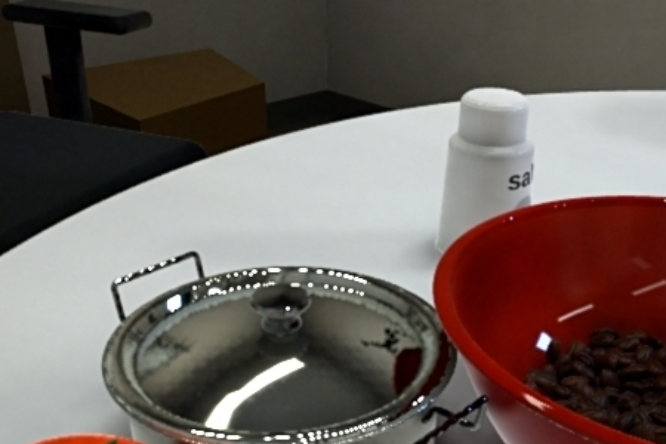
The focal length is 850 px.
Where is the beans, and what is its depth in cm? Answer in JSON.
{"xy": [580, 381], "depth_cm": 27.4}
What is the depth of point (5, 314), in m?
0.329
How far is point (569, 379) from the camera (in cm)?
27.5
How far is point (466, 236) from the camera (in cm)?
27.3
